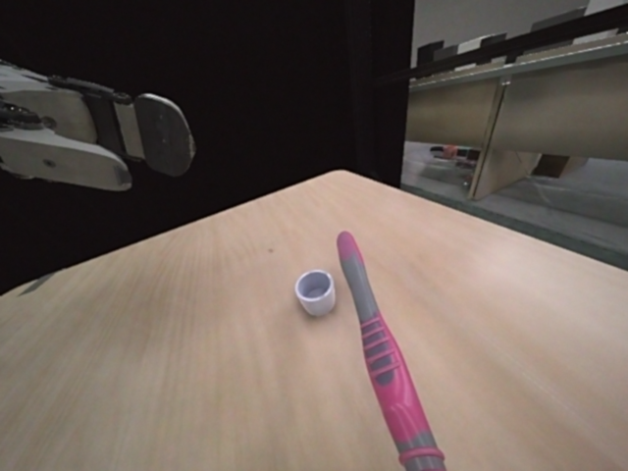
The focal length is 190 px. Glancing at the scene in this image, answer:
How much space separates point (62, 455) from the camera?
111 mm

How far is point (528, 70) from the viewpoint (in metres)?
0.792

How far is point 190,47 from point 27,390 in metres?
1.282

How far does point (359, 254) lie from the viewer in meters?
0.116

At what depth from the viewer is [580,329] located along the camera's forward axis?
4.20 inches

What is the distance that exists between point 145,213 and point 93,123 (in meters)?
1.306

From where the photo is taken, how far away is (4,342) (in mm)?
200

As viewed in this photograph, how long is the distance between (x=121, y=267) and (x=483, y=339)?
416 millimetres

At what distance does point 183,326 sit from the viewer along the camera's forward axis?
0.168 metres

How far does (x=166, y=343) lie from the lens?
157 mm

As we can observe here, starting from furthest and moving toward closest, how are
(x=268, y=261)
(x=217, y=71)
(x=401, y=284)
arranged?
(x=217, y=71), (x=268, y=261), (x=401, y=284)

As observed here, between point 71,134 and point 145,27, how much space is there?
117.3 cm

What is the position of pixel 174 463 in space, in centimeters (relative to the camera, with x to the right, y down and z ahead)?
(-7.2, 11.8, 9.8)

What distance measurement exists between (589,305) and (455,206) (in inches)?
52.36

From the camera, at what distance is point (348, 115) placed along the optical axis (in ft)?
4.228

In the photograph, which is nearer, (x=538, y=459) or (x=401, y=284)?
(x=538, y=459)

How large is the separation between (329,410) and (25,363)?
279mm

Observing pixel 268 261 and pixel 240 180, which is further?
pixel 240 180

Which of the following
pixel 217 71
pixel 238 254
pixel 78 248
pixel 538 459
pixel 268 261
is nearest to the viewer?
pixel 538 459

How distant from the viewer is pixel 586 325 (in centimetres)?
10.7

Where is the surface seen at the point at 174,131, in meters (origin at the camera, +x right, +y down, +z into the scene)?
(-0.115, -0.085, 0.156)

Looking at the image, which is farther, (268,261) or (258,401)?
(268,261)

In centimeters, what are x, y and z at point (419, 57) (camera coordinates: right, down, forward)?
(69.9, -118.1, 126.2)
